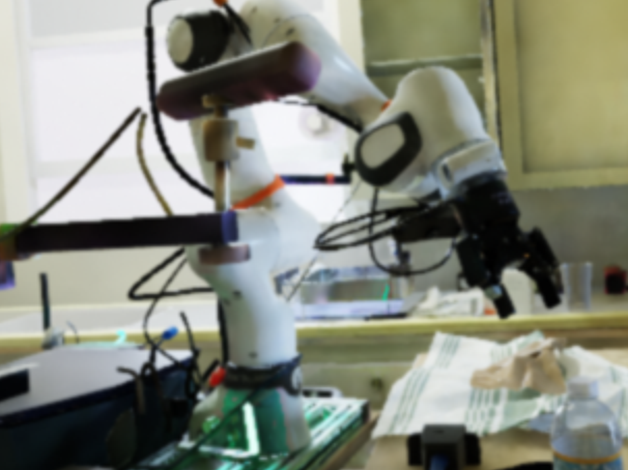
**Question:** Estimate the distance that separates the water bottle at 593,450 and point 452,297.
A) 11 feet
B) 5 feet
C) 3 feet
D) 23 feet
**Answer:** B)

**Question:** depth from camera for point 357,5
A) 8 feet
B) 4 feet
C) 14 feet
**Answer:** A)

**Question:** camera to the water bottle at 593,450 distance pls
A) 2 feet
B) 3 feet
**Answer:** A)

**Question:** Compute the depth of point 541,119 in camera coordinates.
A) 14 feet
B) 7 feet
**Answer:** B)

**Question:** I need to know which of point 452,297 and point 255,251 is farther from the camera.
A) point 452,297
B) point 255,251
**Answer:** A)

